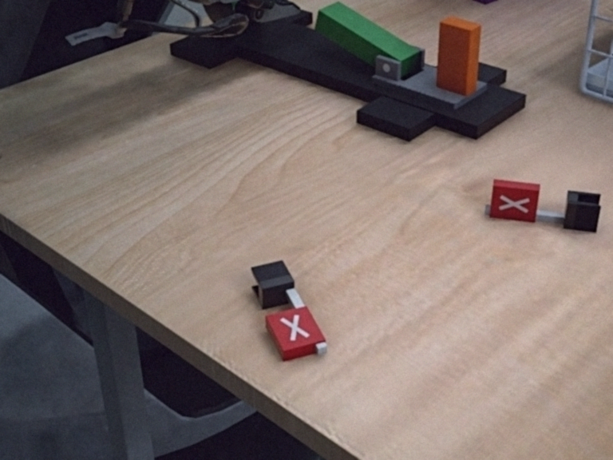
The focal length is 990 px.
camera proximity the red block at [290, 330] vs the holder at [469, 83]:
the red block
the spot at pixel [163, 359] z distance from camera:
117 cm
the spot at pixel [150, 9] observed depth:
112 cm
depth to the spot at pixel [288, 6]:
76 cm
depth reading for the spot at pixel [111, 46]:
121 cm
the spot at pixel [72, 11] to the spot at pixel [92, 431] depth separation:
22 cm
the spot at pixel [262, 453] depth:
109 cm
